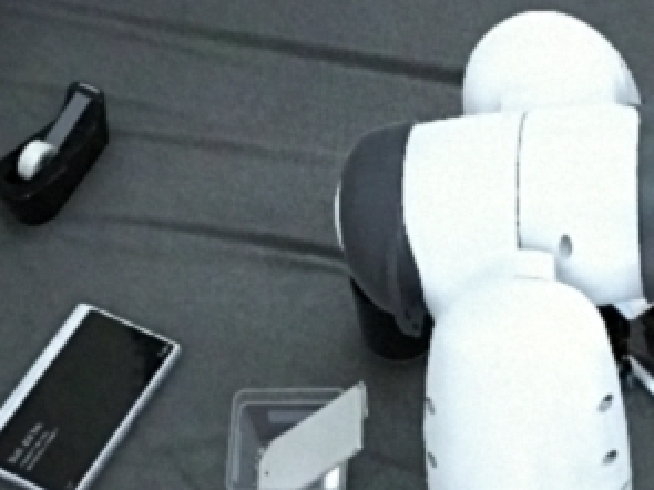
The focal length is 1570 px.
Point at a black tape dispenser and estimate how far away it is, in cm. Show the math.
Location: (83, 149)
Endpoints: (5, 210), (106, 104)
Size in pixels = √((106 - 5)² + (210 - 104)²) = 146 px
Physical size ≈ 15.3 cm
Distance from the camera = focal length × physical size / size in pixels = 1570 × 15.3 / 146 = 164.5 cm
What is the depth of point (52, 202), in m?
1.62
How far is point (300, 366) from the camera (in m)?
1.53
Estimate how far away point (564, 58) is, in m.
0.91
